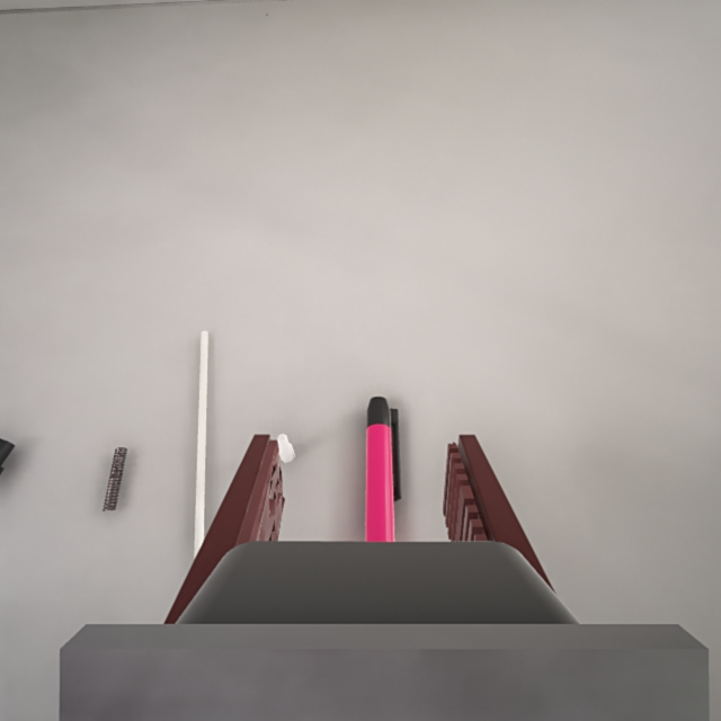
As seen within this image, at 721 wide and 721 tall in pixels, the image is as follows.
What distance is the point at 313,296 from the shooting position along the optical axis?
0.239 m

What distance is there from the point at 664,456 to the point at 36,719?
22.8cm

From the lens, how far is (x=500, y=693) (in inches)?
0.82

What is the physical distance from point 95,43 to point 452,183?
307 mm

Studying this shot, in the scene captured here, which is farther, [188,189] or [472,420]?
[188,189]

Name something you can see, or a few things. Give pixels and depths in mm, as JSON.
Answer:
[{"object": "pink pen barrel", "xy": [383, 498], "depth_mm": 174}, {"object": "white ink refill", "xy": [204, 337], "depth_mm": 221}, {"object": "small metal spring", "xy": [114, 492], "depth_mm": 184}]

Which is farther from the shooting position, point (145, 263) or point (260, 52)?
point (260, 52)

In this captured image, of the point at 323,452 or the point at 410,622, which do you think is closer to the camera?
the point at 410,622

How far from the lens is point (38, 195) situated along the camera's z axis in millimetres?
281

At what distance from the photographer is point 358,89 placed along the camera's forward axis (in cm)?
34.4

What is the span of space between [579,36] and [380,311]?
320mm

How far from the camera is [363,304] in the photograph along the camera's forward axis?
0.236 m

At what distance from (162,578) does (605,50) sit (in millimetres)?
448

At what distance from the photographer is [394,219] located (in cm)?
27.0

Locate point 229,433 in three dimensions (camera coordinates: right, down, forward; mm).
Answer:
(-52, 29, 199)

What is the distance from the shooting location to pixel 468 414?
0.204 metres

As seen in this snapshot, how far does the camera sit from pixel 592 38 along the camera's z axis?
1.267ft

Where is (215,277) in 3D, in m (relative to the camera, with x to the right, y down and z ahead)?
(-0.071, -0.041, 0.246)
